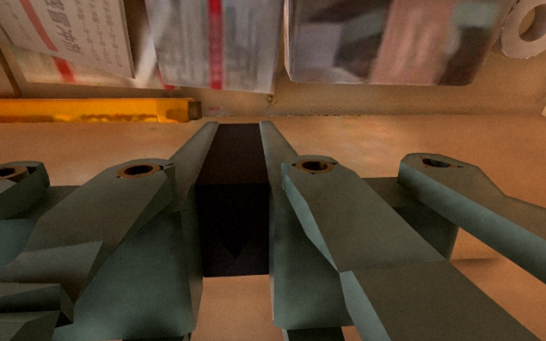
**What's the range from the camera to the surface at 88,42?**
150 mm.

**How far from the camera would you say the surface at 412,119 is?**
203 mm.

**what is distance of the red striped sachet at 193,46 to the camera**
167 mm.

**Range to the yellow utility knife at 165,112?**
170 mm.

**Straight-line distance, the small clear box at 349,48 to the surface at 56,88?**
185 mm.

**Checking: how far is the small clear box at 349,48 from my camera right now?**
155 mm.

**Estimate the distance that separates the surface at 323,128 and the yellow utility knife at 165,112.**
100 mm.

